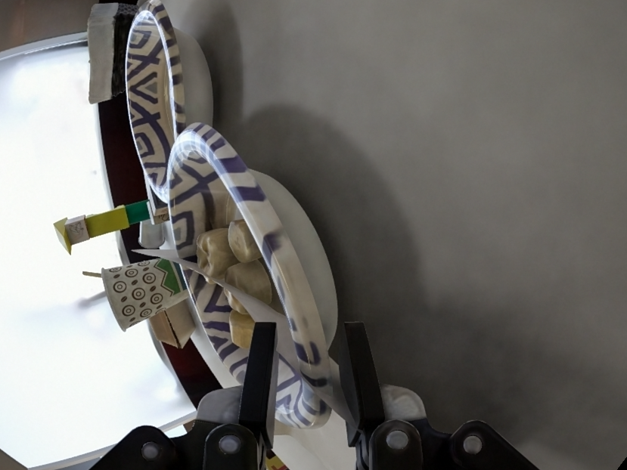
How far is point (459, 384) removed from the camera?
3.09 inches

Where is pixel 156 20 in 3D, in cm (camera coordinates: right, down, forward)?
(-8.3, -11.5, 10.0)

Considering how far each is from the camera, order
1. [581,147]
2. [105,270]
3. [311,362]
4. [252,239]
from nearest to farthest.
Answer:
[581,147] < [311,362] < [252,239] < [105,270]

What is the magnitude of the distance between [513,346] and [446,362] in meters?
0.026

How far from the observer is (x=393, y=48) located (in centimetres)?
6.4

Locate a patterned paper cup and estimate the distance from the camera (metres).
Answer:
[147,296], 0.284 metres

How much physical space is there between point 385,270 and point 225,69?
0.445 feet

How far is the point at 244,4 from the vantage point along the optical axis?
103 mm

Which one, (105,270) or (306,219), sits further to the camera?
(105,270)

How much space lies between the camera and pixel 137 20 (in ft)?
0.402

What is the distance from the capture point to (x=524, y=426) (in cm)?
5.9

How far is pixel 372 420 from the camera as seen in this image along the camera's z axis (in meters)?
0.057

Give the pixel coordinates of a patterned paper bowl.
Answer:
[209, 202]

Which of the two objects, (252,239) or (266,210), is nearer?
(266,210)

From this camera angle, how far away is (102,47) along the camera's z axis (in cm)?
23.6

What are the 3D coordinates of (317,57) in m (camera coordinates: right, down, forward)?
(0.002, -0.063, 0.085)

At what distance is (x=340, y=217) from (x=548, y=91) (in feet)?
0.258

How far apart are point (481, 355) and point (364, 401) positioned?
1.58 inches

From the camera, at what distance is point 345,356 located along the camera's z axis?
0.273 feet
